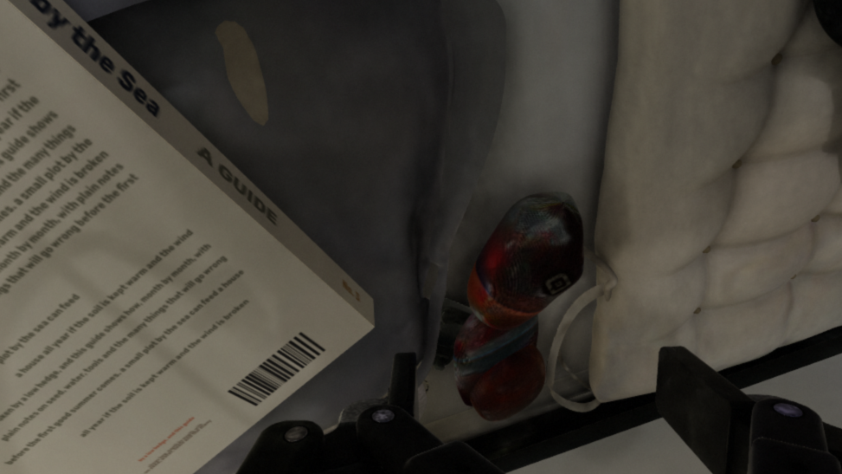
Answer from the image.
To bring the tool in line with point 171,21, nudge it left.
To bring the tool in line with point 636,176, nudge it right.
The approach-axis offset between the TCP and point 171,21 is 35 millimetres.
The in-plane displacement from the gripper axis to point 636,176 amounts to 91 millimetres to the right and 54 millimetres up.
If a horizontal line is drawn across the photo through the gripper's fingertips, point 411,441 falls below it.
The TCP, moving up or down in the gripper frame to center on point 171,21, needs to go 114 millimetres up.
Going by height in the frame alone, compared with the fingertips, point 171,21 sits higher.
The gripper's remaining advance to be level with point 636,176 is 158 millimetres.
